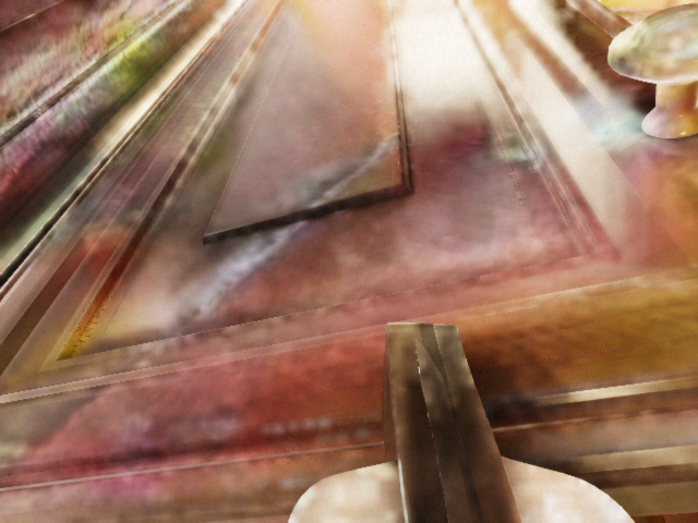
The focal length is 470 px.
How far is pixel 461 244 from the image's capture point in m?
0.134

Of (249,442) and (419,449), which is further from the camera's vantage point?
(249,442)

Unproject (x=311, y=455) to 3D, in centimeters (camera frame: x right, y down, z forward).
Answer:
(-0.7, 3.7, 9.0)

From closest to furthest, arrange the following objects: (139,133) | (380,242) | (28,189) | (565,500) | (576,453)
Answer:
(565,500) → (576,453) → (380,242) → (28,189) → (139,133)

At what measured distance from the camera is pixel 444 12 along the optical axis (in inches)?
11.90

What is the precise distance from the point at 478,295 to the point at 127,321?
11.7 centimetres

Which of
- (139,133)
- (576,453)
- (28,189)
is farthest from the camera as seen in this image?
(139,133)

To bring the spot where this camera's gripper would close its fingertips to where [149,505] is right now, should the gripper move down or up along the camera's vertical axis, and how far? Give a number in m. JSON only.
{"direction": "down", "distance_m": 0.031}

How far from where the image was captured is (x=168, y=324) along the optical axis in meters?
0.153

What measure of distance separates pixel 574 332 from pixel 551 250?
3.9 cm

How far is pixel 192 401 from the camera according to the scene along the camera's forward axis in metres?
0.107

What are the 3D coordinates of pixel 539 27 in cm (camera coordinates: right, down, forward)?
(8.2, -10.1, 20.5)

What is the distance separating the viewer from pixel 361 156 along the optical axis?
0.580 feet

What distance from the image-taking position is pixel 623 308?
0.293 feet

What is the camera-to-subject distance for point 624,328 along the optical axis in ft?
0.283

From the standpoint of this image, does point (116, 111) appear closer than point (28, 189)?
No

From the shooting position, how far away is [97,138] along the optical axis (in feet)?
0.925

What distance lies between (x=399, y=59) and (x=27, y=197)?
0.647 feet

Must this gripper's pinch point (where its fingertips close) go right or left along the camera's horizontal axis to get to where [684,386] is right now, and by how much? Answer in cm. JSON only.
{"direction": "right", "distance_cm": 4.4}

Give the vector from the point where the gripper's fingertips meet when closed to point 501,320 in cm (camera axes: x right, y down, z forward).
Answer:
(2.0, -0.6, 1.8)

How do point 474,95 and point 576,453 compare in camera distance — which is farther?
point 474,95

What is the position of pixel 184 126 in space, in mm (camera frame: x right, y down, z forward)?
(-97, -80, 281)

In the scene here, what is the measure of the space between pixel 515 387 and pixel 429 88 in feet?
0.539

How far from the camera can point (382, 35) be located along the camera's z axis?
0.280m

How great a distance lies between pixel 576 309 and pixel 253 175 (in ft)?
0.456

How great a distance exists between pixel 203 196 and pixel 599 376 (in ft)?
0.567

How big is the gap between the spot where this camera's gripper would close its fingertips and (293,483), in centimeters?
3.3
